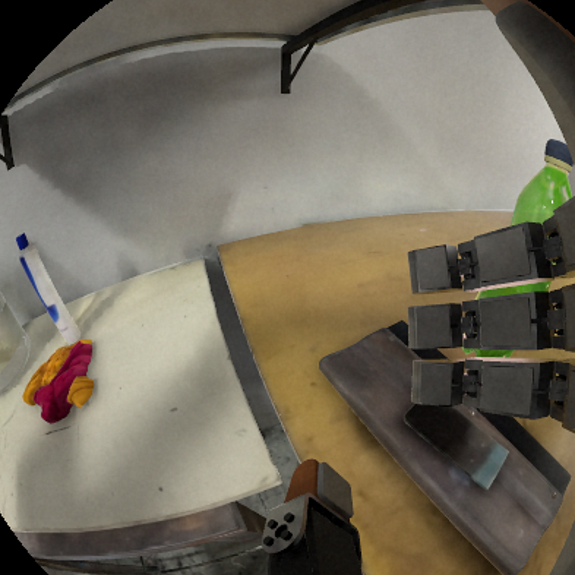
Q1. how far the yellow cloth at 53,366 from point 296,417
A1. about 36.3 cm

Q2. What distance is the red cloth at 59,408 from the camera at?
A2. about 21.4 cm

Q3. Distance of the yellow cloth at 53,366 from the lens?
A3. about 26.4 cm

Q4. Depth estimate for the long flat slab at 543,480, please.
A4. about 9.5 cm

